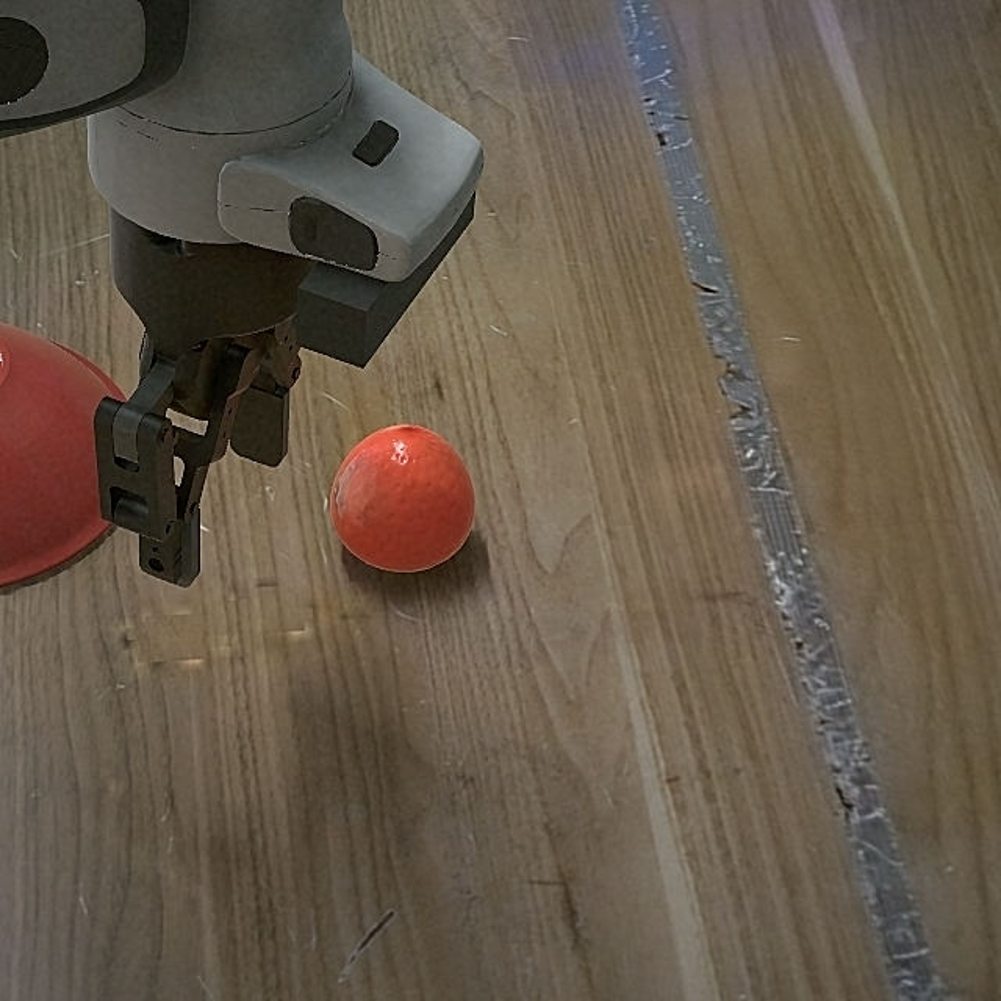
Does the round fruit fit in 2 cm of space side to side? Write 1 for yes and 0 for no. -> 0
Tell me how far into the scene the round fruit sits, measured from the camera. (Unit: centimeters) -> 119.3 cm.
